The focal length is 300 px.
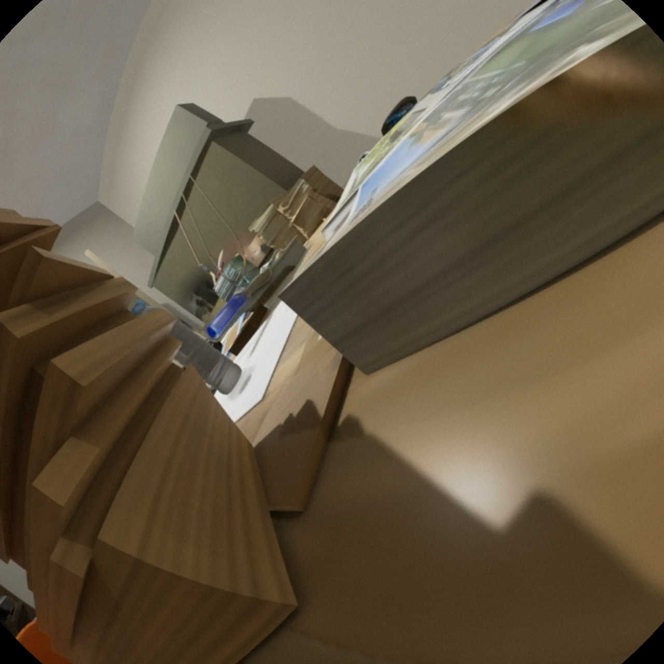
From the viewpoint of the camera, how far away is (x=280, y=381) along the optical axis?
0.899ft

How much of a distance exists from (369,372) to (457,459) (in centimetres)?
7.5

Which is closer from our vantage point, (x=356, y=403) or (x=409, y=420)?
(x=409, y=420)

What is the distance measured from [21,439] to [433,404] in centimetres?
17.8

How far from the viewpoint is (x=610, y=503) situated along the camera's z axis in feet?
0.107

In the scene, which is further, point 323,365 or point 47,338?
point 323,365

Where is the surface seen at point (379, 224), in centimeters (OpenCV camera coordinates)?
(1.6, -3.6, 9.5)

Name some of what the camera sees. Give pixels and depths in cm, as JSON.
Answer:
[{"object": "flat board", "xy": [294, 453], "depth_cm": 14.5}]

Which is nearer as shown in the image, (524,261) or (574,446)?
(574,446)

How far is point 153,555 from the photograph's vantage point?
6.1 centimetres

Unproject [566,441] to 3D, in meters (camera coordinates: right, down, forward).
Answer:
(0.051, 0.024, 0.049)

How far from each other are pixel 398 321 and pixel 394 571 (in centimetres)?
8.8

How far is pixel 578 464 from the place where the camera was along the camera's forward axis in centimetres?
4.4

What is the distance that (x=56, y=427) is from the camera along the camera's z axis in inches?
2.66

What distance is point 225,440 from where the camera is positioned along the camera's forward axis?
165mm

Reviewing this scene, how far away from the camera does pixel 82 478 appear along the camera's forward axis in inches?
2.47

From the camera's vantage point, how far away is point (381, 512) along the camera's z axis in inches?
3.29

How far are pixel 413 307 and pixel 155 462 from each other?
11.8 cm
